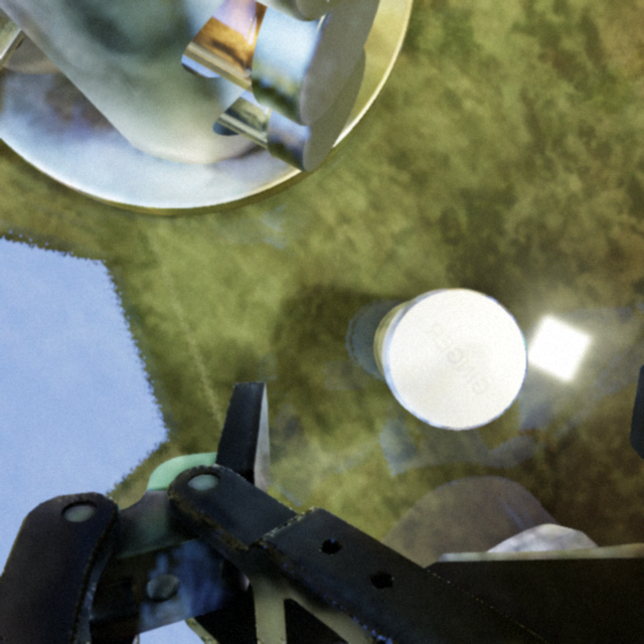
The spot at pixel (97, 391) — depth (inches)? Roughly is fine.
about 11 inches
Quick one: depth of the spot at pixel (41, 238) (inches)? Roughly is fine.
about 11 inches
From this vantage point, how far off is the spot at pixel (105, 125) (inches)? Roughly is fine.
about 10 inches
How far apart, point to point, are the spot at pixel (581, 628) and the spot at pixel (41, 238) (inches)? Roughly is fine.
about 11 inches
Pick the nearer of the spot at pixel (581, 628) and the spot at pixel (240, 211).
the spot at pixel (581, 628)
For my depth test, please say which of the spot at pixel (341, 540) and the spot at pixel (58, 363) is the farther object.
the spot at pixel (58, 363)
How far from the spot at pixel (240, 211) is the spot at pixel (341, 540) (inches)? Roughly is fine.
about 9 inches
